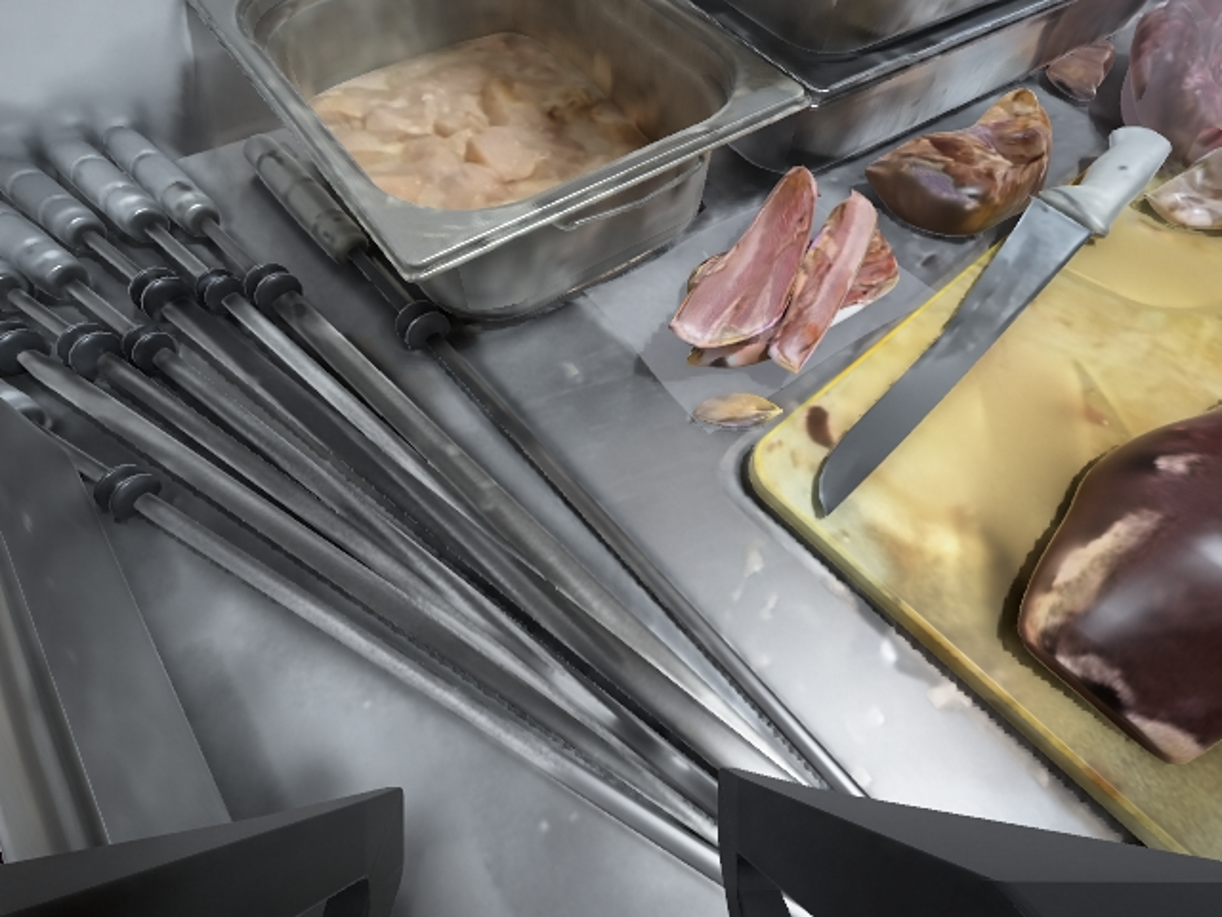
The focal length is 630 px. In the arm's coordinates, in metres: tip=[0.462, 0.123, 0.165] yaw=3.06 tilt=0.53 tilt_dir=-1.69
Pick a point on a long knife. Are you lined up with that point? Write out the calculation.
Long knife: at (993, 310)
Spot straight below the gripper: (580, 827)
Error right in the picture ≈ 0.246 m
Error up in the picture ≈ 0.273 m
Picture right, in the arm's axes = (cos(yaw), sin(yaw)) = (cos(3.06), sin(3.06)) = (-0.997, 0.082)
Picture up, in the arm's axes = (-sin(yaw), cos(yaw)) = (-0.082, -0.997)
Move = error right × picture right + error up × picture up = 0.246 × (-0.997, 0.082) + 0.273 × (-0.082, -0.997) = (-0.268, -0.252) m
New position = tip + move = (0.462, 0.123) + (-0.268, -0.252) = (0.194, -0.129) m
Distance to move = √((-0.268)² + (-0.252)²) = 0.368 m
Lined up (within 0.02 m)? 0.368 ≥ 0.02, so no
